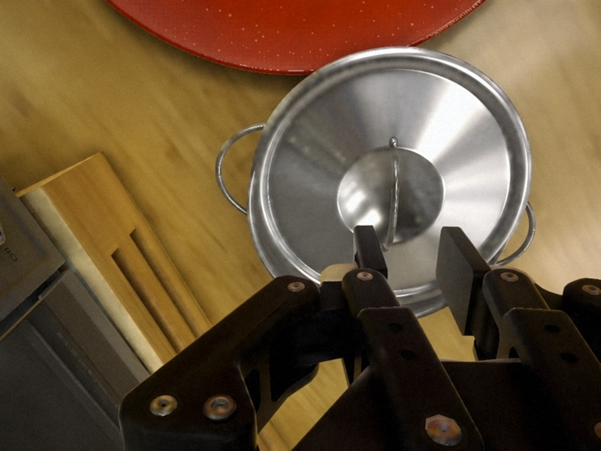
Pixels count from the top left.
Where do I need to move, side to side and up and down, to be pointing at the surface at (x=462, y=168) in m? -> Right: 0.029 m and up: 0.020 m
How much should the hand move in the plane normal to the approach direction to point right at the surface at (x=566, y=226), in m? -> Right: 0.112 m and down: 0.032 m
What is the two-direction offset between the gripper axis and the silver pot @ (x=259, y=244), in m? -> Left: 0.058 m and down: 0.019 m
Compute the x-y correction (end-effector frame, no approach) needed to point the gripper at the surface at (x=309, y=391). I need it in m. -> Left: 0.035 m and down: 0.154 m
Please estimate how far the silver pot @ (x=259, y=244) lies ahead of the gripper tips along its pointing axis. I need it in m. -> About 0.042 m
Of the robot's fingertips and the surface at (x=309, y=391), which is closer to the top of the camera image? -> The robot's fingertips
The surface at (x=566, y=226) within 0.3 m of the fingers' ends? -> Yes
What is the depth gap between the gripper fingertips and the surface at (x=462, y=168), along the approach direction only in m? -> About 0.038 m
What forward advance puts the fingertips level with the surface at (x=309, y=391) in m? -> About 0.098 m
